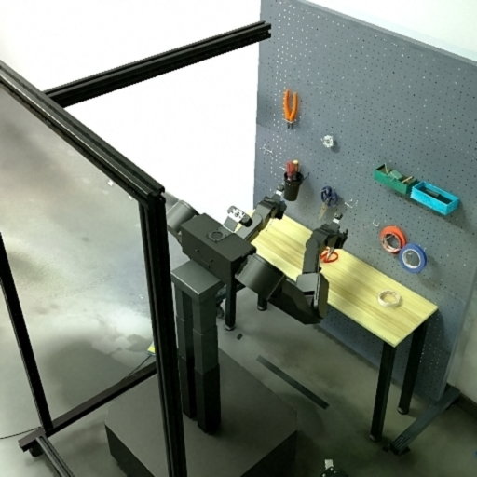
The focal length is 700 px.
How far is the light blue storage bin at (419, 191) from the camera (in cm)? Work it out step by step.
Physical size ≈ 16.7 cm
Opposite edges: (413, 187), (455, 208)
Size in the image = √((455 - 413)² + (208 - 187)²) = 47 px
Distance from the camera = focal length × physical size / size in the image = 700 × 16.7 / 47 = 248.7 cm
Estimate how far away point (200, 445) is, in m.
2.72
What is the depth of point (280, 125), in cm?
300.0
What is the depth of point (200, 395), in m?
2.63
